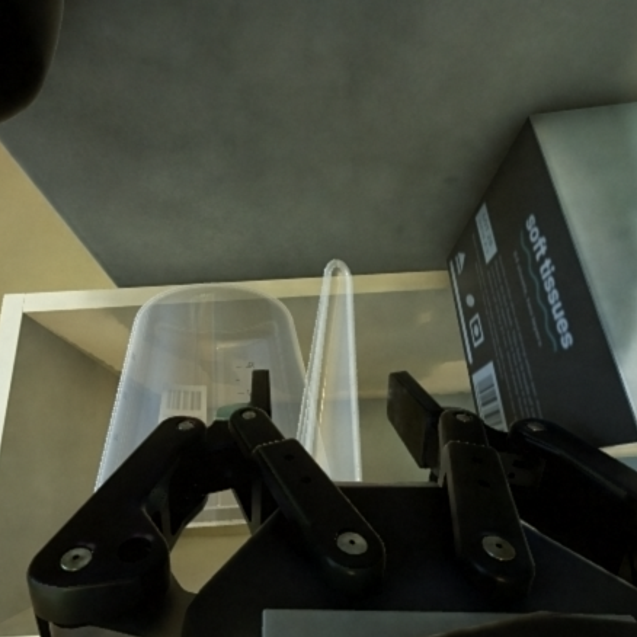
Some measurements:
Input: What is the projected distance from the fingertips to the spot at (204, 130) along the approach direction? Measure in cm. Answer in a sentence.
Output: The along-axis distance from the fingertips to the spot at (204, 130) works out to 0.5 cm.
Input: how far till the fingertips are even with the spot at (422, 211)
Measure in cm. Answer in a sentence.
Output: To be level with the spot at (422, 211), the gripper must still advance 4.8 cm.
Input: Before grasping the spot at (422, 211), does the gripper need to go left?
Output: no
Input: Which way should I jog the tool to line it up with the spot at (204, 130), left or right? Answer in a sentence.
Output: To reach the spot at (204, 130), the hand has to go left.
